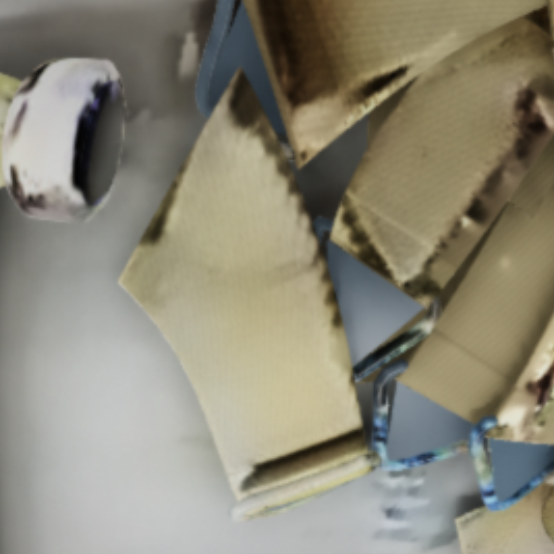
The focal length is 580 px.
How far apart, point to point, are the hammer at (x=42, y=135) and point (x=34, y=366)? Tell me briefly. I'd say 3.1in.
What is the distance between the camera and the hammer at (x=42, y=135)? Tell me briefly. The hammer at (x=42, y=135) sits about 4.3in away.
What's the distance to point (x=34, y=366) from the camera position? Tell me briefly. Looks like 6.3in.
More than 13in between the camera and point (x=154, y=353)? No.
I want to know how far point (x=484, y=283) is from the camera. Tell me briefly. Estimated at 6.0in.
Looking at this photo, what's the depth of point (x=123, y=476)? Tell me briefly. Looks like 6.7in.
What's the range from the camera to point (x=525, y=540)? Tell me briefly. Its depth is about 7.2in.
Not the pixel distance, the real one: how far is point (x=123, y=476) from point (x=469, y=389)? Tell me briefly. Roughly 4.2in.
